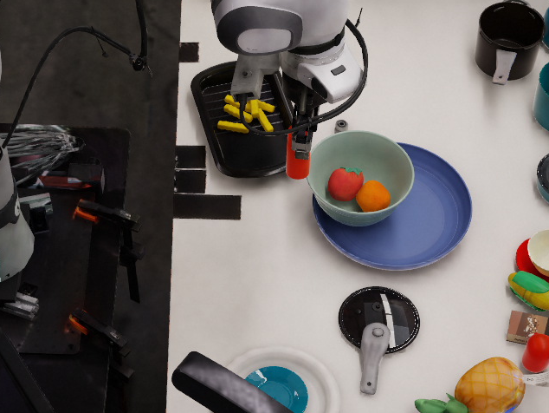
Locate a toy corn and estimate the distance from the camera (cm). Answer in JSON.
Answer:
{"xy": [532, 295], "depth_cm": 203.4}

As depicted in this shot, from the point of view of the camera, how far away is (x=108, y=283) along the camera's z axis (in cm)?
211.8

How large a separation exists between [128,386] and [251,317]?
0.88 metres

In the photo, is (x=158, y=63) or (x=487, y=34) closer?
(x=487, y=34)

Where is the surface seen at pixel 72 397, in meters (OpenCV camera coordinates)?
(-0.295, 0.278, 1.991)

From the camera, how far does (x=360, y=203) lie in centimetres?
211.2

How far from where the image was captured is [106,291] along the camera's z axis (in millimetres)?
2109

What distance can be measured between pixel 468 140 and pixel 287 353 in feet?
1.73

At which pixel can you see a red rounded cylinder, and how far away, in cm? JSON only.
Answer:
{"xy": [540, 358], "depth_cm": 194.8}

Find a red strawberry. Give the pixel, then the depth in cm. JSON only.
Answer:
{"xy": [343, 180], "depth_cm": 212.0}

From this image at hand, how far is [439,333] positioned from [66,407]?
55.8cm

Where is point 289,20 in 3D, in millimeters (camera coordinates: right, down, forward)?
(19, -237, 1744)

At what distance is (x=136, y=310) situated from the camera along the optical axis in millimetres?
2961

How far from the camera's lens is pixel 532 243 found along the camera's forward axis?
209.3cm

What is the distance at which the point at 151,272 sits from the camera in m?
3.02

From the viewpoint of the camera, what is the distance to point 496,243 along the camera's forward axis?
6.998ft

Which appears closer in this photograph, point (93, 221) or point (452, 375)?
point (452, 375)

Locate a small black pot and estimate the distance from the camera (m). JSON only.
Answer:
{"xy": [513, 23], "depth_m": 2.381}

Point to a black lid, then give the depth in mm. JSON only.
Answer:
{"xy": [376, 333], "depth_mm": 1999}

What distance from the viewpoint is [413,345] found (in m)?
2.01

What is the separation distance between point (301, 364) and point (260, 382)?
0.07 meters

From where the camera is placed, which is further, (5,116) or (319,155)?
(5,116)
